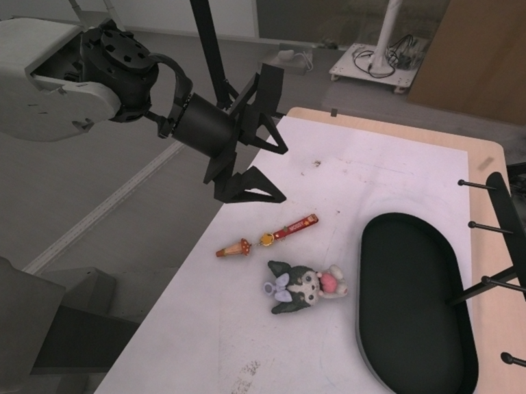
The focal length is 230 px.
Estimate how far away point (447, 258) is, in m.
0.41
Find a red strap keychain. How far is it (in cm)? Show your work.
Location: (309, 220)
Edges: (219, 257), (317, 217)
Apparent span = √((317 - 219)² + (257 - 217)²) = 106 px
True span ≈ 21.9 cm
Depth = focal length × true span / apparent span = 230 × 21.9 / 106 = 47.5 cm
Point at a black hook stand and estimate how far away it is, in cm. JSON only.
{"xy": [409, 281], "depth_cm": 39.8}
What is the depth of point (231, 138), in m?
0.25
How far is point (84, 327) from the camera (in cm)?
51.1
